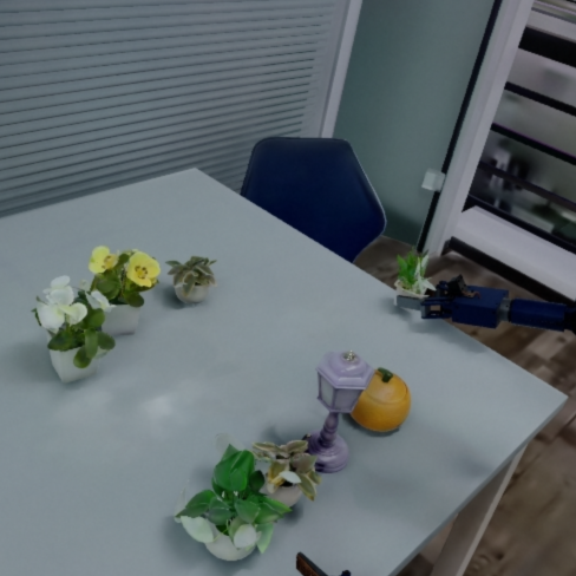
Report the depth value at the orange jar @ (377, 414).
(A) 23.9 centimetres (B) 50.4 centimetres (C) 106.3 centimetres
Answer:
C
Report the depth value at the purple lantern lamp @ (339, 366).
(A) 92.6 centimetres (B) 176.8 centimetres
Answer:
A
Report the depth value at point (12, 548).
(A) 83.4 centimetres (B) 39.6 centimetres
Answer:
A
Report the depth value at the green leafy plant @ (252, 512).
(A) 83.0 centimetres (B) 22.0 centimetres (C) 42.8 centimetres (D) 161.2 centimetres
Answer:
A
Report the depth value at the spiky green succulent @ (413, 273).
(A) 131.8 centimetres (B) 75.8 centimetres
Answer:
A
